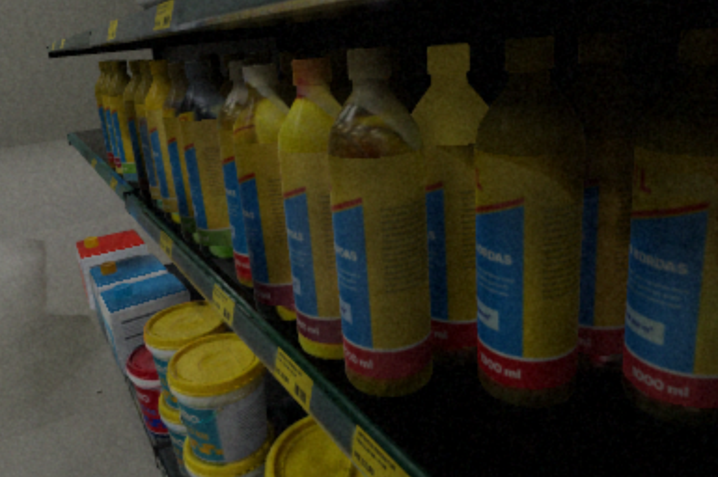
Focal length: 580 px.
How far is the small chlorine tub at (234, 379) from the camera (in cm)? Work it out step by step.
Real size ≈ 25.3 cm
Opposite edges: (203, 337), (246, 458)
Apparent size = sqrt((246 - 203)^2 + (458 - 337)^2) = 128 px
Depth = focal length * real size / apparent size = 580 * 25.3 / 128 = 114.6 cm
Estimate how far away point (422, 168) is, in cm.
45.7
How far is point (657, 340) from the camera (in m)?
0.42
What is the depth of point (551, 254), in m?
0.42
